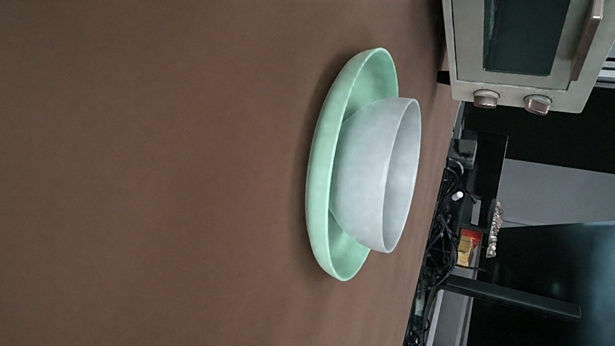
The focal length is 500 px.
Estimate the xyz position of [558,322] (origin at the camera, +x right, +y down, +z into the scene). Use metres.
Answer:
(0.603, 0.360, 1.207)

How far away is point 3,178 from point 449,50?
59.8 cm

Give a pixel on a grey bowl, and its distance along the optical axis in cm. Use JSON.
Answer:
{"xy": [375, 205], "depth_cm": 33.2}

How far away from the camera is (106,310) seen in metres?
0.178

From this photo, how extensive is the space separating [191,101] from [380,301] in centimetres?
51.0

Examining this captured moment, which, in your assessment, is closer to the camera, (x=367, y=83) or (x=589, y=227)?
(x=367, y=83)

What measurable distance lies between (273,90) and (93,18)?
0.128m

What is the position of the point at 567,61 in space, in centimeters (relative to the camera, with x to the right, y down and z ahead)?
(31.3, -13.4, 60.7)

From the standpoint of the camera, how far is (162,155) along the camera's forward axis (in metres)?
0.193

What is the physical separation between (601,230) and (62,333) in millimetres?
1520

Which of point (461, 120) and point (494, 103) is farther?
point (461, 120)

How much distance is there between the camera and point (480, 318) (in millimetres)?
1241

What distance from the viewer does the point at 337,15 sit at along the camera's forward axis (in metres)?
0.341

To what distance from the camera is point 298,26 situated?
28.7 centimetres

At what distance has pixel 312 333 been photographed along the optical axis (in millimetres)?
405

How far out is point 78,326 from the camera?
0.549 feet

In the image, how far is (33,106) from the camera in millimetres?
138

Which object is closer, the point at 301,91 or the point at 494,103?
the point at 301,91

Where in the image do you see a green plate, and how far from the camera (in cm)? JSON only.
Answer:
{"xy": [366, 79], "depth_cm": 41.3}
